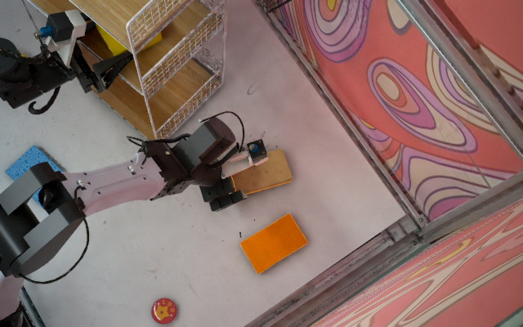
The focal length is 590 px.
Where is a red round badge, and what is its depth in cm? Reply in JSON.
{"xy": [162, 310], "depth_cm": 109.6}
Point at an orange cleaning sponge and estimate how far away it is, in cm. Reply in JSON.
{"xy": [266, 248], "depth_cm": 112.8}
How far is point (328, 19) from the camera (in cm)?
114.5
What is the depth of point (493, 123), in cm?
79.3
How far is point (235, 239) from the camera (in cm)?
115.1
